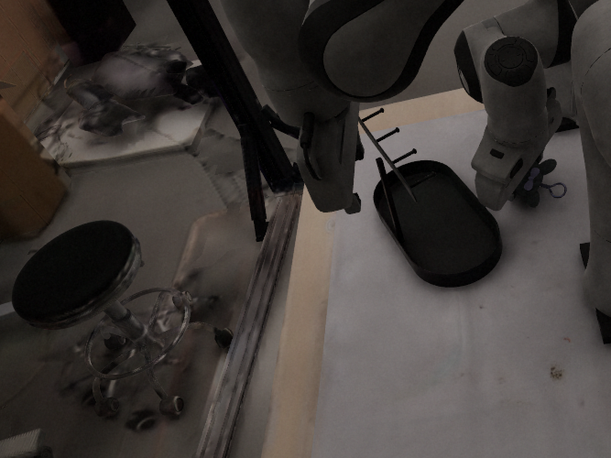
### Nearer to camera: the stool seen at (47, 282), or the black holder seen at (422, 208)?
the black holder

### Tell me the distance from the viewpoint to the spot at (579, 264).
902 millimetres

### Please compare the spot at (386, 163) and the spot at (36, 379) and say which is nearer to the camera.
the spot at (386, 163)

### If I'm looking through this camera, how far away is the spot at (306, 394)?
956 millimetres

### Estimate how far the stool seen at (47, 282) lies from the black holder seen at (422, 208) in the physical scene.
1005 millimetres

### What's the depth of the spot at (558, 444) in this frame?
737 millimetres

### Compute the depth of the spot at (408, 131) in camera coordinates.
1276 millimetres

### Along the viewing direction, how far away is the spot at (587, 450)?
718 millimetres

